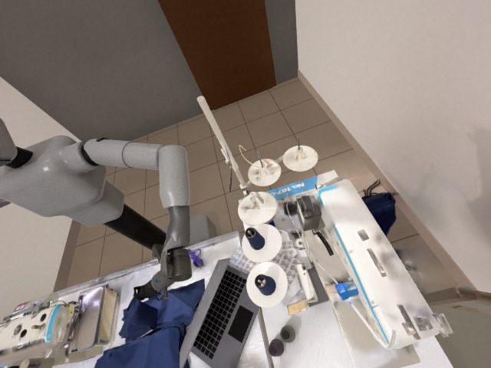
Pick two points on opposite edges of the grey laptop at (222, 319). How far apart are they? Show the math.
Real size ≈ 20.2 cm
Edge pixels: (197, 309), (249, 330)
Size in pixels = √((249 − 197)² + (330 − 309)²) = 56 px
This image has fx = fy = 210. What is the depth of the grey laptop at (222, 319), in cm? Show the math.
Distance = focal length × real size ÷ size in pixels = 210 × 20.2 ÷ 56 = 75.8 cm
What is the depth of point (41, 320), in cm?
73.9
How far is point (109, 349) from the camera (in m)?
0.85
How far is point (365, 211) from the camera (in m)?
0.59
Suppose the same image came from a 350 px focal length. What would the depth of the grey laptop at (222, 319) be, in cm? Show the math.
Distance = focal length × real size ÷ size in pixels = 350 × 20.2 ÷ 56 = 126.2 cm
